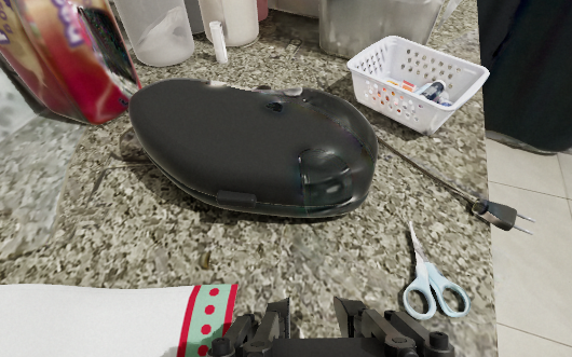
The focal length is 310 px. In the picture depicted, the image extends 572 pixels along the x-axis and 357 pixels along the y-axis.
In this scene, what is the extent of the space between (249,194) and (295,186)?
0.043 meters

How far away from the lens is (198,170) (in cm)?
27.7

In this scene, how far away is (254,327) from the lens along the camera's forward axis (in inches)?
5.86

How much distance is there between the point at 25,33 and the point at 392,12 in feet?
1.439

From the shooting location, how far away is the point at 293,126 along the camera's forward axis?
0.302 m

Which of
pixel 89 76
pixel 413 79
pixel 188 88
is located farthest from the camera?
pixel 413 79

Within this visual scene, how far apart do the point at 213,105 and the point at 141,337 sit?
8.57 inches

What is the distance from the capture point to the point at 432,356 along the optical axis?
0.104 metres

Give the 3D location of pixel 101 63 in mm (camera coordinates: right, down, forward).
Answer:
(-215, -135, 378)

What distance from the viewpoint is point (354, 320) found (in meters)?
0.156

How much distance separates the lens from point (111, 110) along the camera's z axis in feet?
1.371

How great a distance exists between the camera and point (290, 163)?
0.270 m

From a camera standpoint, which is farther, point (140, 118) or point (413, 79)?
point (413, 79)

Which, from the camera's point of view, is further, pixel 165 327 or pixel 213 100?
pixel 213 100

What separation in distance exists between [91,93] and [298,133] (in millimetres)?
272

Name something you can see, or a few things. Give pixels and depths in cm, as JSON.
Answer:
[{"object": "translucent jar", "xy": [141, 5], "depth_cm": 44.4}, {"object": "black power cord", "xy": [495, 214], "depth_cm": 30.1}, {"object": "black sandwich maker", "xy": [262, 173], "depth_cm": 26.7}, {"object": "small white cylinder", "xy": [218, 51], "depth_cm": 50.6}, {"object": "light blue scissors", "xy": [426, 273], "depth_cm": 26.6}, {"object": "white plastic basket", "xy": [390, 44], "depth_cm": 45.9}]

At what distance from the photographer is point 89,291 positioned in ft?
0.873

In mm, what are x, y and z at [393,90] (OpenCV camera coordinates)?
(131, -108, 381)
